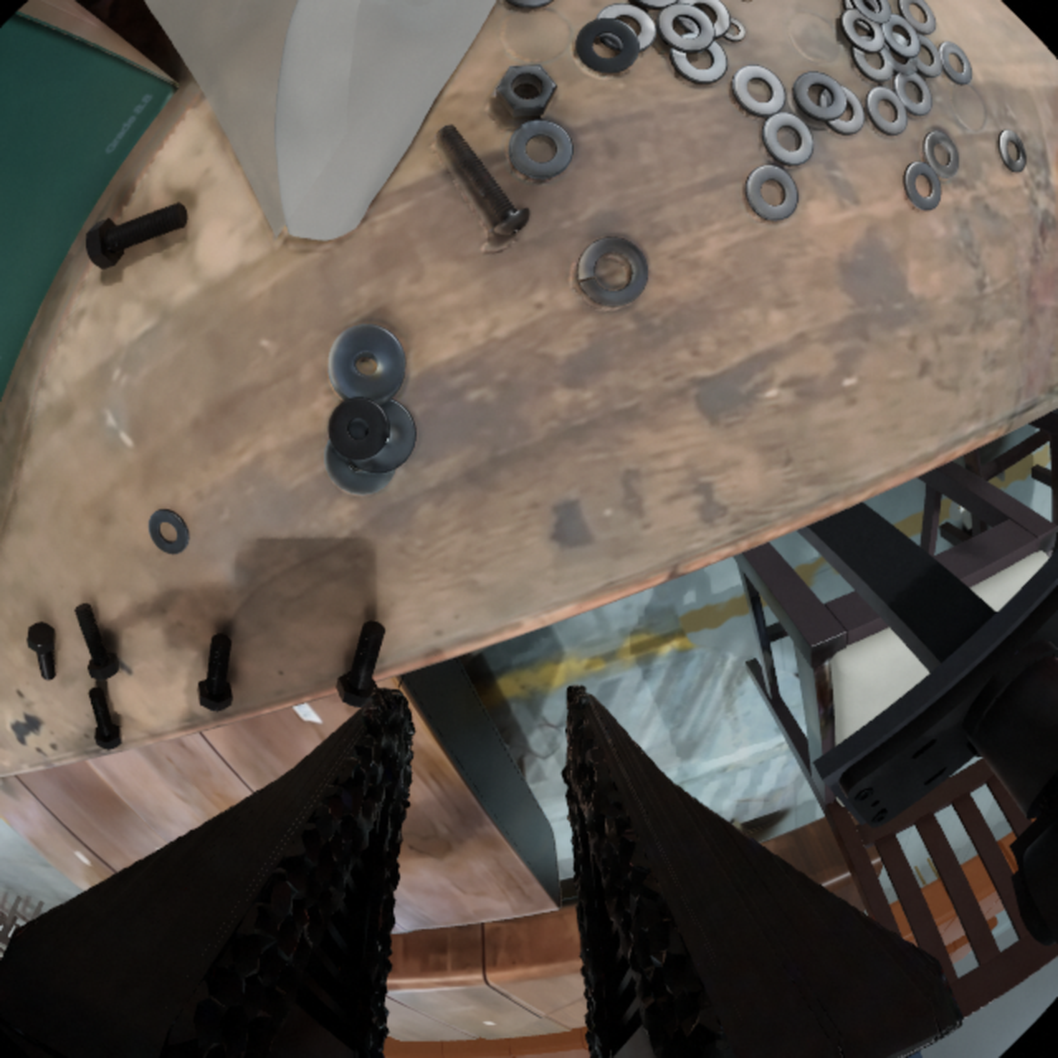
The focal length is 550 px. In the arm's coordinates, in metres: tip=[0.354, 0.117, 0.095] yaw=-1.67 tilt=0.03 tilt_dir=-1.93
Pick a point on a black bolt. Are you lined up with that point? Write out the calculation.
Black bolt: pixel (500, 207)
Going straight down, the gripper lands at: (489, 535)
Error right in the picture ~ 0.003 m
Error up in the picture ~ 0.092 m
Picture right, in the arm's axes = (cos(yaw), sin(yaw)) = (cos(-1.67), sin(-1.67)) = (-0.099, -0.995)
Picture up, in the arm's axes = (-sin(yaw), cos(yaw)) = (0.995, -0.099)
Move = error right * picture right + error up * picture up = 0.003 * (-0.099, -0.995) + 0.092 * (0.995, -0.099) = (0.091, -0.012) m
New position = tip + move = (0.354, 0.117) + (0.091, -0.012) = (0.445, 0.105) m
Length of the move = sqrt(0.091**2 + (-0.012)**2) = 0.092 m
Lined up (within 0.02 m)? 0.092 >= 0.02, so no
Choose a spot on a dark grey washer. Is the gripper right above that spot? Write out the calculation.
Dark grey washer: pixel (402, 445)
Going straight down, the gripper lands at: (489, 535)
Error right in the picture ~ -0.023 m
Error up in the picture ~ 0.030 m
Picture right, in the arm's axes = (cos(yaw), sin(yaw)) = (cos(-1.67), sin(-1.67)) = (-0.099, -0.995)
Picture up, in the arm's axes = (-sin(yaw), cos(yaw)) = (0.995, -0.099)
Move = error right * picture right + error up * picture up = -0.023 * (-0.099, -0.995) + 0.030 * (0.995, -0.099) = (0.032, 0.020) m
New position = tip + move = (0.354, 0.117) + (0.032, 0.020) = (0.386, 0.137) m
Length of the move = sqrt(0.032**2 + 0.020**2) = 0.038 m
Lined up (within 0.02 m)? 0.038 >= 0.02, so no
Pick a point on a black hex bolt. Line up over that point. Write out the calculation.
Black hex bolt: pixel (214, 693)
Going straight down, the gripper lands at: (489, 535)
Error right in the picture ~ -0.105 m
Error up in the picture ~ -0.059 m
Picture right, in the arm's axes = (cos(yaw), sin(yaw)) = (cos(-1.67), sin(-1.67)) = (-0.099, -0.995)
Picture up, in the arm's axes = (-sin(yaw), cos(yaw)) = (0.995, -0.099)
Move = error right * picture right + error up * picture up = -0.105 * (-0.099, -0.995) + (-0.059) * (0.995, -0.099) = (-0.048, 0.110) m
New position = tip + move = (0.354, 0.117) + (-0.048, 0.110) = (0.306, 0.227) m
Length of the move = sqrt((-0.048)**2 + 0.110**2) = 0.120 m
Lined up already (within 0.02 m)? 0.120 >= 0.02, so no
